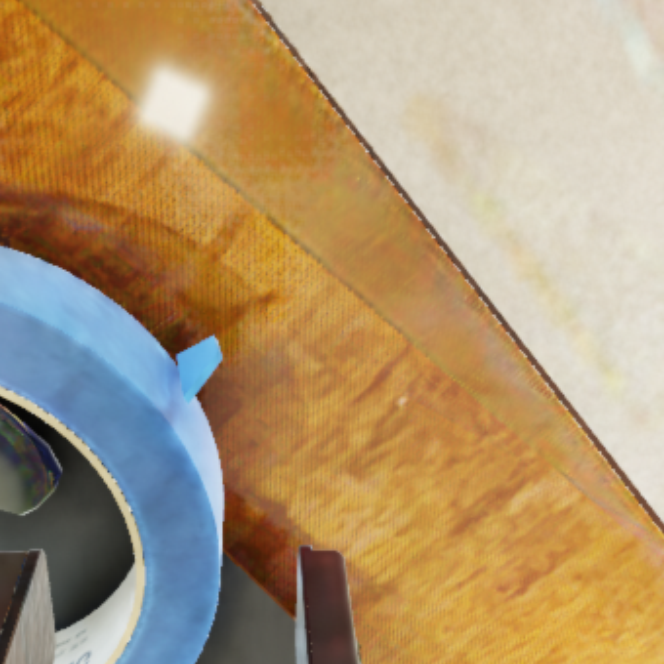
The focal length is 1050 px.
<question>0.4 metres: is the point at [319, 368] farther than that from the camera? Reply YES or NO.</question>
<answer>NO</answer>
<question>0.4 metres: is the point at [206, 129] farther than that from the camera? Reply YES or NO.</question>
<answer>NO</answer>
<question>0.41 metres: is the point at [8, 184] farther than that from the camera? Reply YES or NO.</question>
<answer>NO</answer>
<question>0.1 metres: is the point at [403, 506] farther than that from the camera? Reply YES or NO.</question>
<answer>YES</answer>
